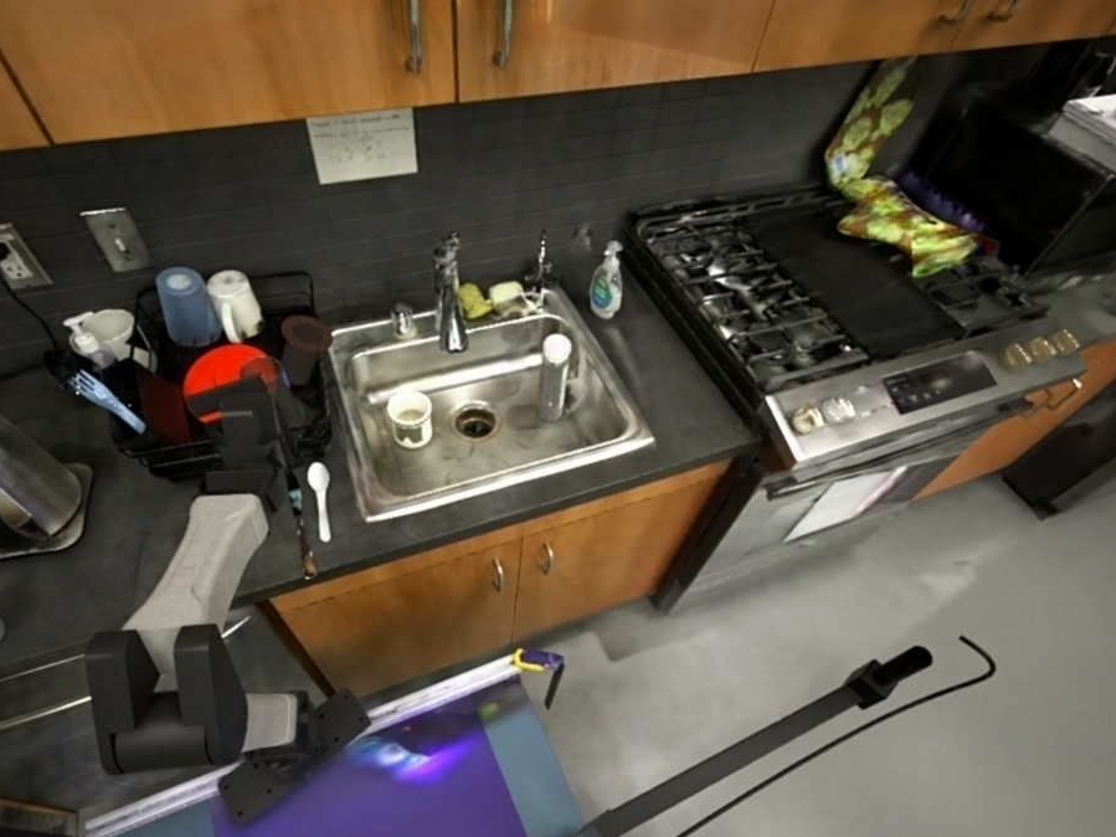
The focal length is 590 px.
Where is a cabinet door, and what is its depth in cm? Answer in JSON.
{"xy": [481, 592], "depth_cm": 128.3}
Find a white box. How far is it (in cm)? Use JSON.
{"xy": [1107, 133], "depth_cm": 116.1}
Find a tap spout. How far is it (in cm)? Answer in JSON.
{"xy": [451, 335], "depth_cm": 97.1}
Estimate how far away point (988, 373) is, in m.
1.197
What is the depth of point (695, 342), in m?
1.238
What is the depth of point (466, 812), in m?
0.816
